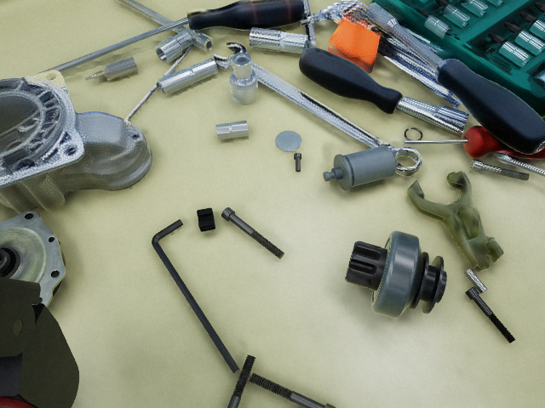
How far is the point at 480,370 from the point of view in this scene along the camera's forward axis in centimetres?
24.7

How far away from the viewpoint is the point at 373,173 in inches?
11.67

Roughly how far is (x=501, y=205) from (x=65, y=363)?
11.27 inches

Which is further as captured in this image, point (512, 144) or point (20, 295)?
point (512, 144)

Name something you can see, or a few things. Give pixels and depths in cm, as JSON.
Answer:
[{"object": "silver combination wrench", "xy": [272, 78], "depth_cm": 36.2}, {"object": "grey bit socket", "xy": [109, 68], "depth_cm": 36.4}]

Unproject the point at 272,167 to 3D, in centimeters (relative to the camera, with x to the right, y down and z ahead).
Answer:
(0.0, -2.8, 32.3)

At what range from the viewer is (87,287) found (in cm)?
27.7

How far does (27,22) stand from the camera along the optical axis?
41.6 cm

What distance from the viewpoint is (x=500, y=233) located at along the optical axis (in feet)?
0.955

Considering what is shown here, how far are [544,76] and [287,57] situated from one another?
8.08 inches

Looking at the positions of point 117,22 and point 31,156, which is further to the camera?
point 117,22

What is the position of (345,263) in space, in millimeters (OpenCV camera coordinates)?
(48, 39, 282)

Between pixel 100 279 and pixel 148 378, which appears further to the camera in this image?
pixel 100 279

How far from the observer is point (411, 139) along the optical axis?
1.086ft

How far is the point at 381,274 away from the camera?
240 millimetres

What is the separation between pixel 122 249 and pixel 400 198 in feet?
0.645

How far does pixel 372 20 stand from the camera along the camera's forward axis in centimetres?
38.6

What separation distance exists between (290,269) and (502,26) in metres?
0.293
